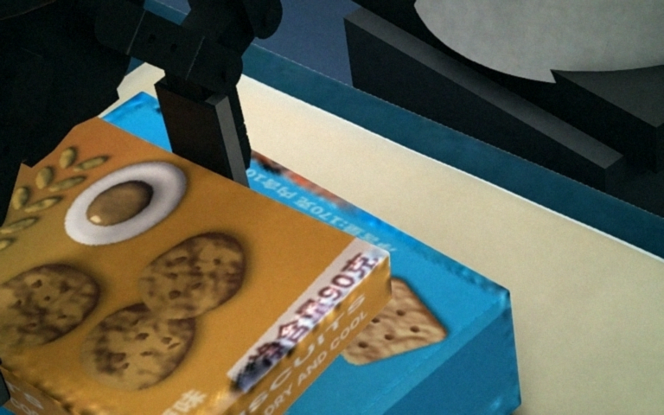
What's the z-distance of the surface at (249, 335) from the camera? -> ~474 mm.
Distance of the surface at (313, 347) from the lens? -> ~477 mm.
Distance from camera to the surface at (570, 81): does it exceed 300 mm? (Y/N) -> Y.
